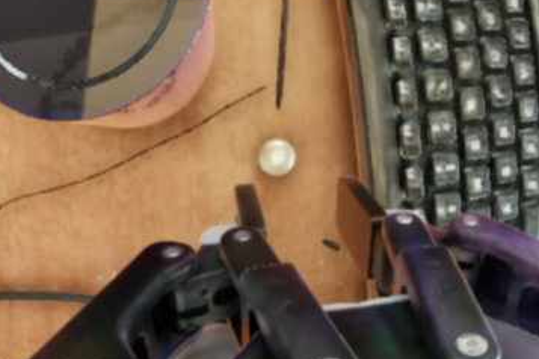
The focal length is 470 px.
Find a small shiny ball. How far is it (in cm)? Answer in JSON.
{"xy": [272, 160], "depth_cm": 21.5}
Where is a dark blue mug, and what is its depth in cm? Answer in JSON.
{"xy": [41, 35], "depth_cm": 12.9}
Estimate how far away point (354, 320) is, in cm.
8.8
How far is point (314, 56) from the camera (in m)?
0.222
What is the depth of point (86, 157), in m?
0.226
